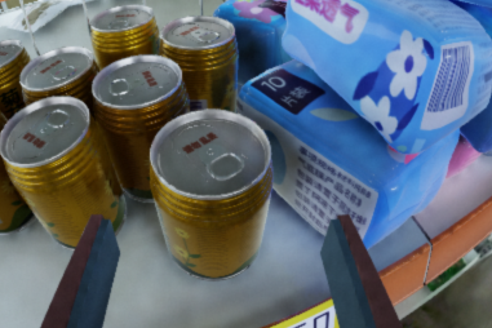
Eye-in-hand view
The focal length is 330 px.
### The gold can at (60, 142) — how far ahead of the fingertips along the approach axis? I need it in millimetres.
49 mm forward.

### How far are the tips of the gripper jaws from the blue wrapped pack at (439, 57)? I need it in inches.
4.6 in in a straight line.

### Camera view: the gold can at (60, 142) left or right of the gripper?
Going by the photo, left.

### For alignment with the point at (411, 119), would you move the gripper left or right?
Right, I think.

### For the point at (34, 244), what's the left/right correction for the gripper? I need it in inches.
It comes to 5.4 in to the left.

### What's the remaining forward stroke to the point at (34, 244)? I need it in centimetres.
Close to 4.9 cm.

